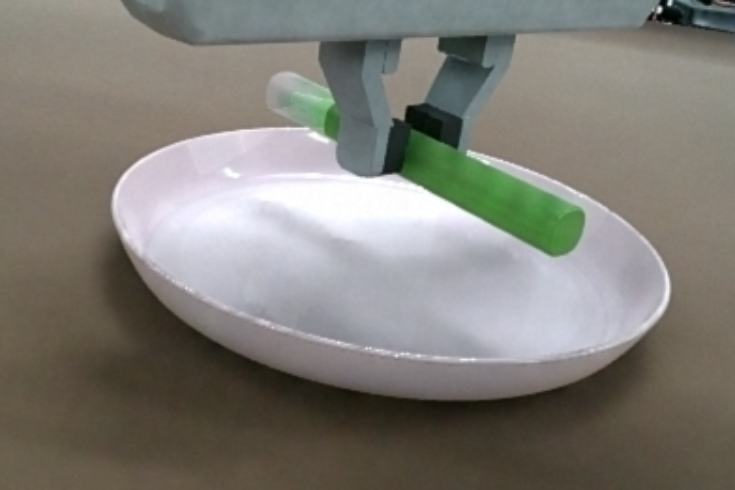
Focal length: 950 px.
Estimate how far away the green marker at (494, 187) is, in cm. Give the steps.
Real size ≈ 1.5 cm
Endpoints: (480, 218), (502, 171)
Size in pixels = √((502 - 480)² + (218 - 171)²) = 52 px
Distance from the camera = focal length · real size / size in pixels = 950 · 1.5 / 52 = 27.4 cm
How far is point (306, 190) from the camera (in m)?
0.38
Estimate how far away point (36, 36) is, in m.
0.58
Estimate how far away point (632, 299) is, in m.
0.31
